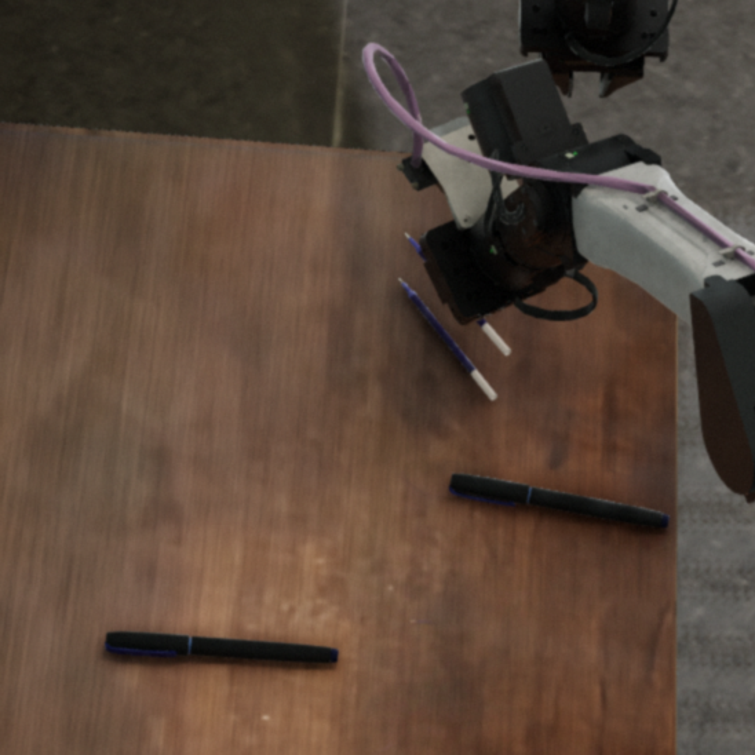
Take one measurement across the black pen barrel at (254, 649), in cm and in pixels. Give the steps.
Real size ≈ 9.5 cm
Opposite edges: (190, 645), (337, 655)
Apparent size = √((337 − 190)² + (655 − 645)²) = 147 px
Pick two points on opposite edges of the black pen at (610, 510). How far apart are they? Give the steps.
Real size ≈ 9.4 cm
Opposite edges: (530, 495), (668, 521)
Apparent size = √((668 − 530)² + (521 − 495)²) = 140 px
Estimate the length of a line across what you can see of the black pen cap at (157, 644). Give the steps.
Real size ≈ 5.4 cm
Opposite edges: (104, 642), (188, 646)
Apparent size = √((188 − 104)² + (646 − 642)²) = 84 px
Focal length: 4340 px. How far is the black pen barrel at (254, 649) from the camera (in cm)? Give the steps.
Depth = focal length × real size / apparent size = 4340 × 9.5 / 147 = 280.5 cm
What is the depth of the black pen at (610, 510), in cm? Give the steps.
Depth = focal length × real size / apparent size = 4340 × 9.4 / 140 = 291.4 cm
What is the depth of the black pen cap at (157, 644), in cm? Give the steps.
Depth = focal length × real size / apparent size = 4340 × 5.4 / 84 = 279.0 cm
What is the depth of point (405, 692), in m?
2.802
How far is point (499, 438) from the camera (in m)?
2.962
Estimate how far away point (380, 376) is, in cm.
299.0
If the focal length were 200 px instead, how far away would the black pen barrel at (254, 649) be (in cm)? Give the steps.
Depth = focal length × real size / apparent size = 200 × 9.5 / 147 = 12.9 cm
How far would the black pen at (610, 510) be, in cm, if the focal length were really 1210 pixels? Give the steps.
Depth = focal length × real size / apparent size = 1210 × 9.4 / 140 = 81.2 cm
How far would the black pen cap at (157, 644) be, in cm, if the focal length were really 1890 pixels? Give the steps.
Depth = focal length × real size / apparent size = 1890 × 5.4 / 84 = 121.5 cm
